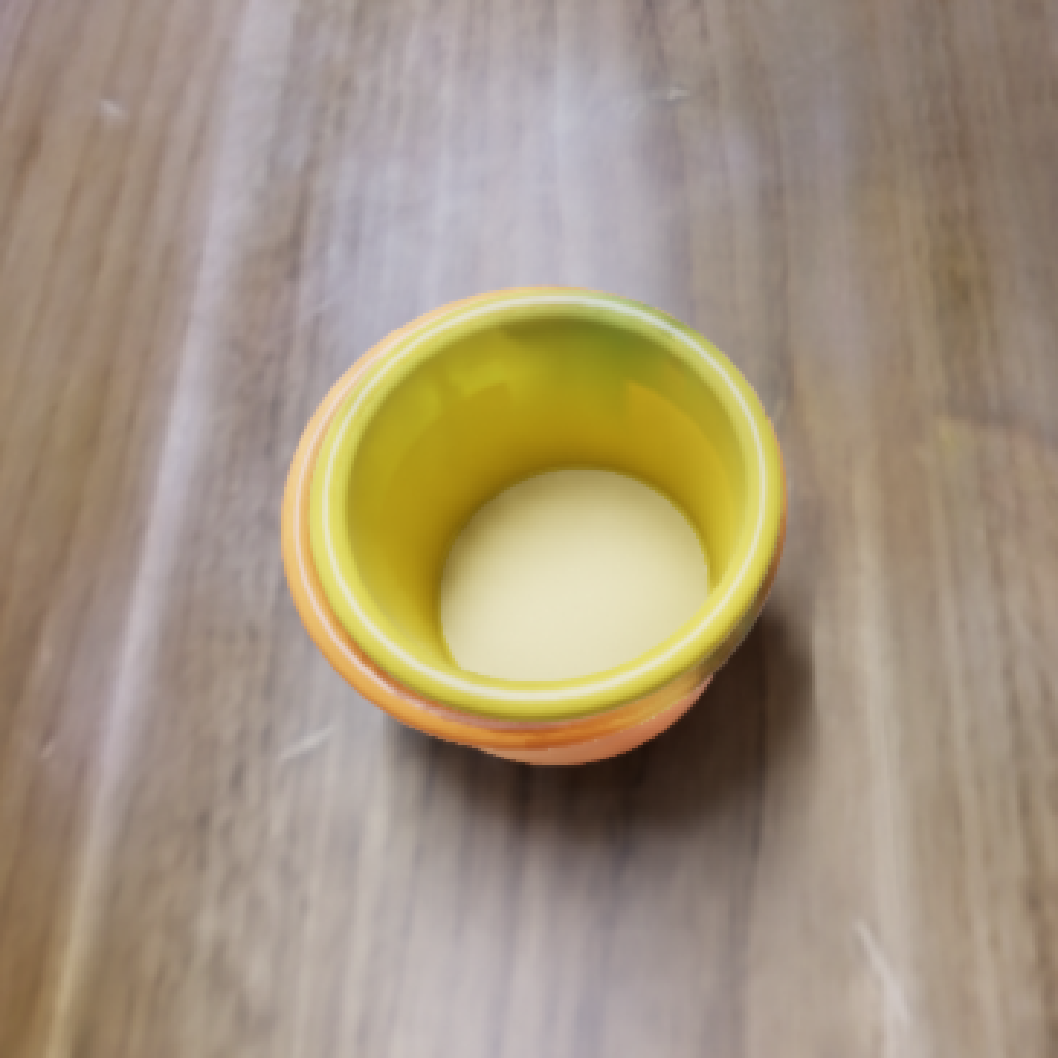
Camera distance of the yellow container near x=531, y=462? 19.3cm
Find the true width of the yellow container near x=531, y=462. 5.5cm
